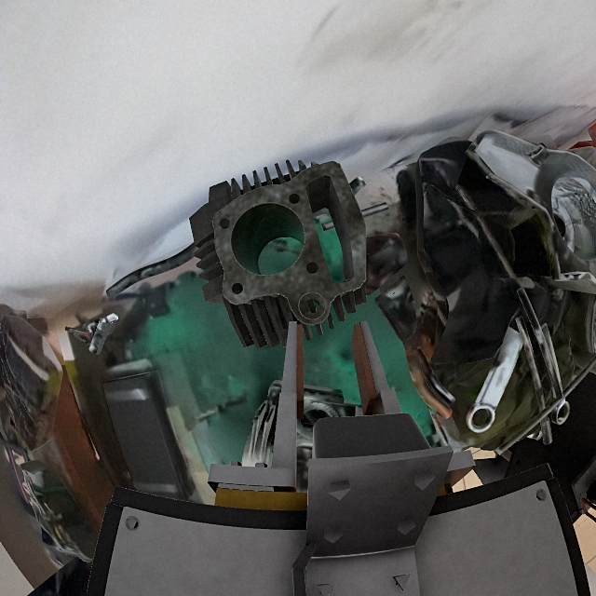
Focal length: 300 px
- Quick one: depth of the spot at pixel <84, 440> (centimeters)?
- roughly 64.6cm
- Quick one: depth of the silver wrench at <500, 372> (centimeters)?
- roughly 24.6cm
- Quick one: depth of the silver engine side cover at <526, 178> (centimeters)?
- roughly 19.6cm
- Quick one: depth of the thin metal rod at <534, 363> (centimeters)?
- roughly 23.4cm
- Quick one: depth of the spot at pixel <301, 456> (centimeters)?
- roughly 22.6cm
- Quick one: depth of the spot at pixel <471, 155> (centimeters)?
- roughly 19.0cm
